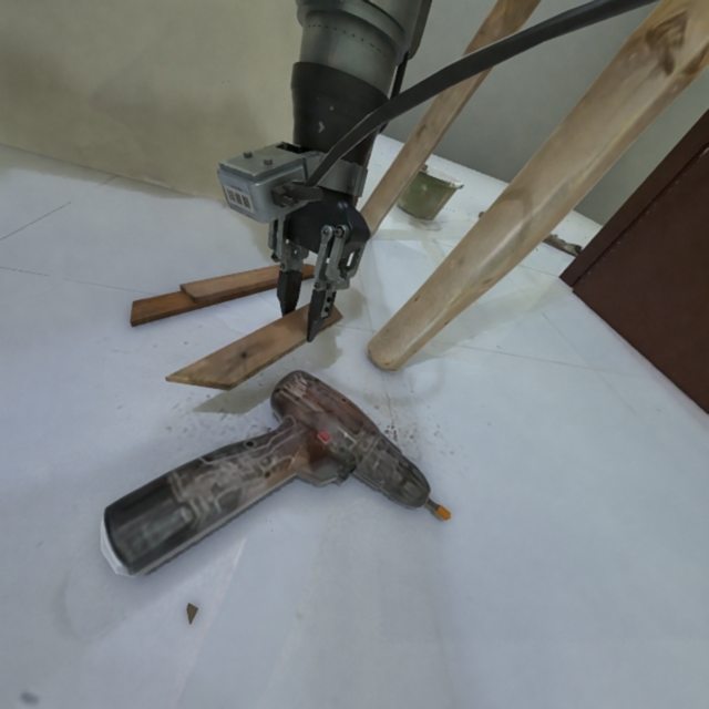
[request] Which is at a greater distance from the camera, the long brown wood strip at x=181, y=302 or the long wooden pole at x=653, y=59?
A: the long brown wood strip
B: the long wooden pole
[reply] A
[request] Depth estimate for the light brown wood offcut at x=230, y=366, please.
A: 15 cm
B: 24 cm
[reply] B
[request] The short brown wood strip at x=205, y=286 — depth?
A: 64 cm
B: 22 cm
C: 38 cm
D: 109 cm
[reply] C
